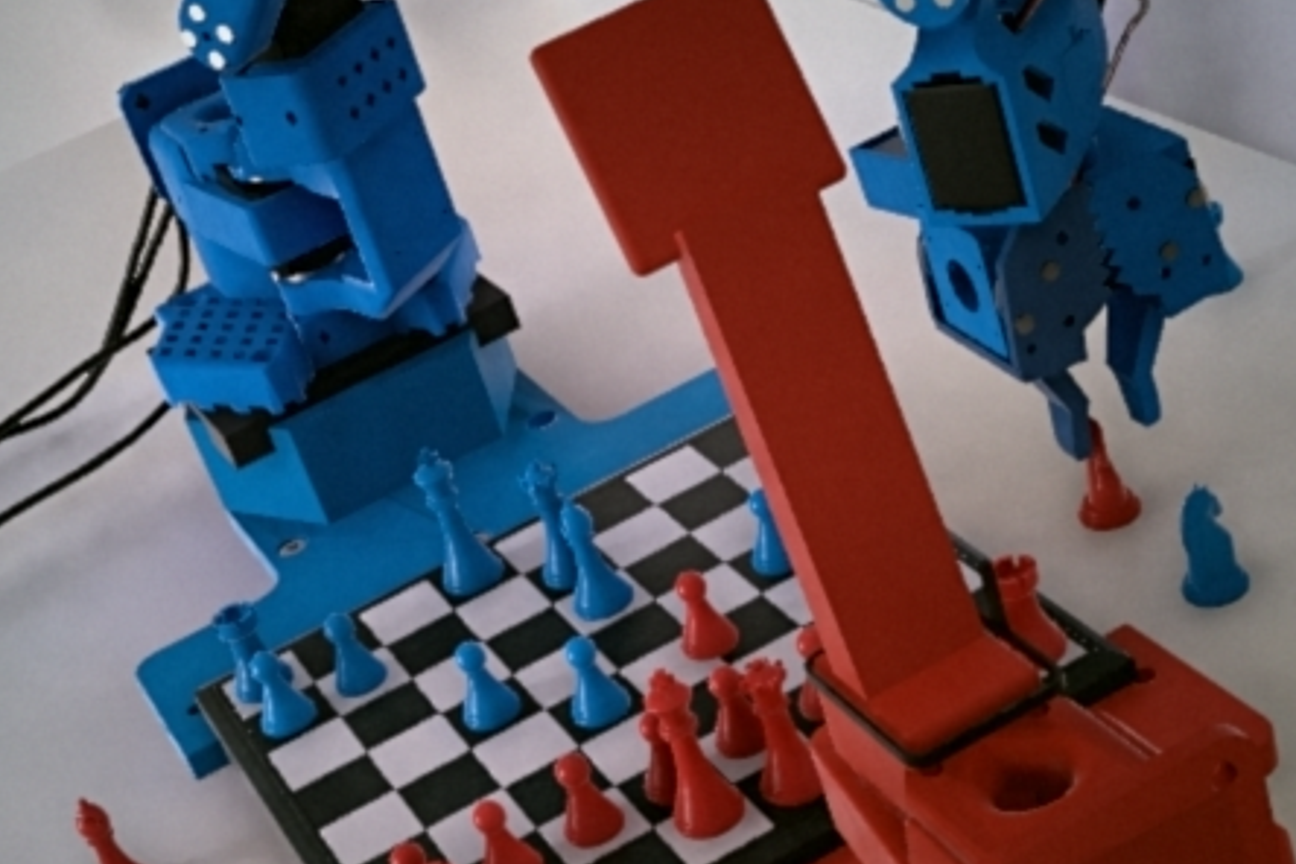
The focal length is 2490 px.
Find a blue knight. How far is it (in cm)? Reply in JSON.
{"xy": [1209, 541], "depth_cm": 61.0}
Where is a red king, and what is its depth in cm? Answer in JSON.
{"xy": [696, 807], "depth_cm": 57.1}
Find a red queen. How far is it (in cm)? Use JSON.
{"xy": [801, 777], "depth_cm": 57.1}
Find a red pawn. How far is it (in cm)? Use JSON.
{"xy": [503, 850], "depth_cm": 57.5}
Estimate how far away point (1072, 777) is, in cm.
40.1
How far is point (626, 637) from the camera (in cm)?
65.2
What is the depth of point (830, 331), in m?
0.403
